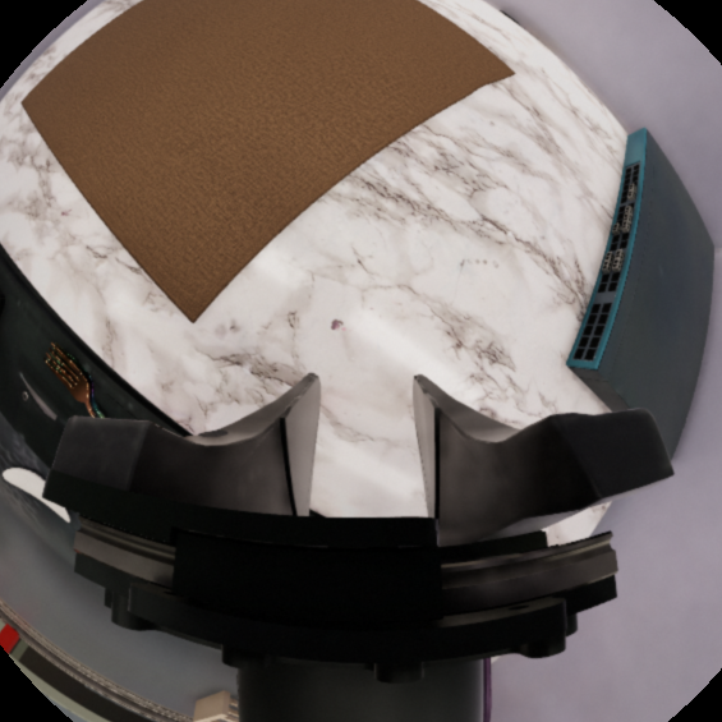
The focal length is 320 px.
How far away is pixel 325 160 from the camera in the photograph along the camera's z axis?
0.230 m

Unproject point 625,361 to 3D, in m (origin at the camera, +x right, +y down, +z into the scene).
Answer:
(0.276, -0.001, 0.254)

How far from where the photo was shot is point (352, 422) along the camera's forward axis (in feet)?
0.824

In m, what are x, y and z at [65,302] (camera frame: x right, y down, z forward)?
(-0.266, -0.054, 0.197)

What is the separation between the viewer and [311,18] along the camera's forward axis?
0.209m

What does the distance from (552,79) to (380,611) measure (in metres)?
0.563

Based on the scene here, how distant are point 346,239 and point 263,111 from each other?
0.150 metres

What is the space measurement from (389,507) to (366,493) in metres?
0.027

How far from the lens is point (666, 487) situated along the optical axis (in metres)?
0.287

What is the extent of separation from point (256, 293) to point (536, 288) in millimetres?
256

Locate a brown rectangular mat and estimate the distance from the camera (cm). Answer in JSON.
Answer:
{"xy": [312, 63], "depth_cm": 21.7}

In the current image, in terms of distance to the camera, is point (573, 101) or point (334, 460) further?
point (573, 101)

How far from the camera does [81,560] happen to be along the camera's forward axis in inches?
1.13

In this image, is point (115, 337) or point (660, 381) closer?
point (115, 337)

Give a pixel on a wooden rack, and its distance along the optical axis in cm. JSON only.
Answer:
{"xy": [224, 697], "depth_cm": 23.3}

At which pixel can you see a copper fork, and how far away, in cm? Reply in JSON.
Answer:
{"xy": [82, 385], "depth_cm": 20.3}

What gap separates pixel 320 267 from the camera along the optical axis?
0.782ft

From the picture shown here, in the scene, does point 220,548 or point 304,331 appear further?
point 304,331

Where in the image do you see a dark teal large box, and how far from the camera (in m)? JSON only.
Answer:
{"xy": [635, 330], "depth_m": 0.255}

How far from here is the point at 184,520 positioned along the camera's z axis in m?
0.028

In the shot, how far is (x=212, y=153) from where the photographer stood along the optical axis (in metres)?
0.212
